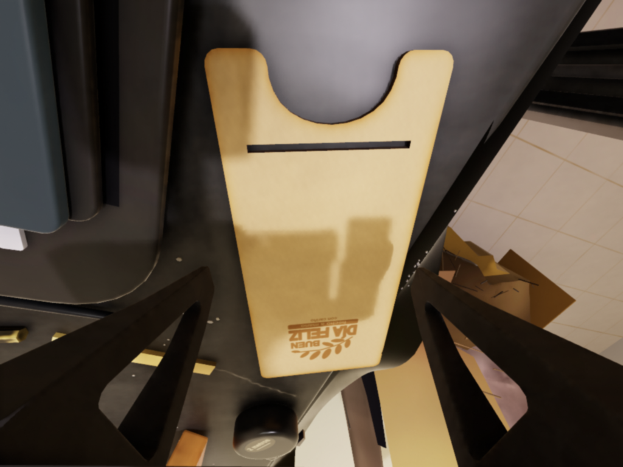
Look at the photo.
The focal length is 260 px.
> In the actual world, the black tape measure at pixel x=278, y=425 is how far from the spot at x=275, y=39?
about 231 millimetres
> From where this photo was taken, how far away is the spot at x=382, y=171?
about 110 millimetres
> Can you tell me which is farther away, the spot at x=544, y=342 or the black tape measure at pixel x=278, y=425?
the black tape measure at pixel x=278, y=425
> Do you think the large tan panel at pixel x=348, y=264 or the spot at x=128, y=65 is closer to the camera?
the spot at x=128, y=65
> Measure the large tan panel at pixel x=348, y=264 to the spot at x=126, y=330, straight line.
about 96 millimetres
> What depth would a depth sensor at the camera report for the spot at x=478, y=242?
about 1126 millimetres
> In this picture, how far from the camera is the spot at x=126, y=330?
about 65 millimetres
